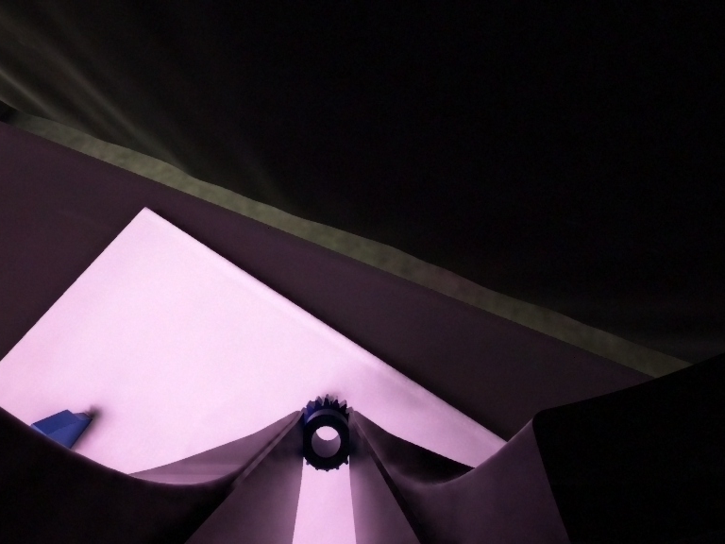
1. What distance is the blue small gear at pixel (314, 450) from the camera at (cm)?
10.3
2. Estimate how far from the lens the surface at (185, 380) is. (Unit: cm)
17.4
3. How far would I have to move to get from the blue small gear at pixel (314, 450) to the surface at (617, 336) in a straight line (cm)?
115.0
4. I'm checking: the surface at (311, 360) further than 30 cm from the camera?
nope
